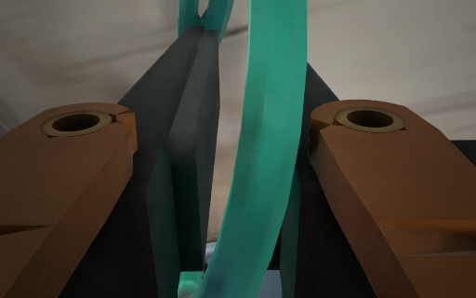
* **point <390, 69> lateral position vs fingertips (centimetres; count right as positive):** +4.8
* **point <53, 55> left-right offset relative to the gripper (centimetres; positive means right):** -5.5
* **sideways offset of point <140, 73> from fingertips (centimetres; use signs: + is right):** -2.9
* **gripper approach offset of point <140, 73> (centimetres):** 2.4
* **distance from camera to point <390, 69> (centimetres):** 13.0
